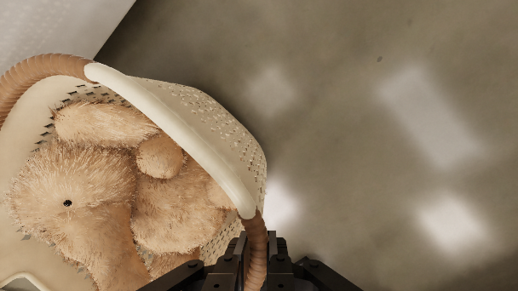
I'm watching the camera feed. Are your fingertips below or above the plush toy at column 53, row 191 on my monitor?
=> below
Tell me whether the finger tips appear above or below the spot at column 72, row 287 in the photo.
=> above
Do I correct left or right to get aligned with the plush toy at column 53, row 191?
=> left
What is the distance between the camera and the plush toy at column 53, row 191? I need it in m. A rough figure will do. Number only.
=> 0.18
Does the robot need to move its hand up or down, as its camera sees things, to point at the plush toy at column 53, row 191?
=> up
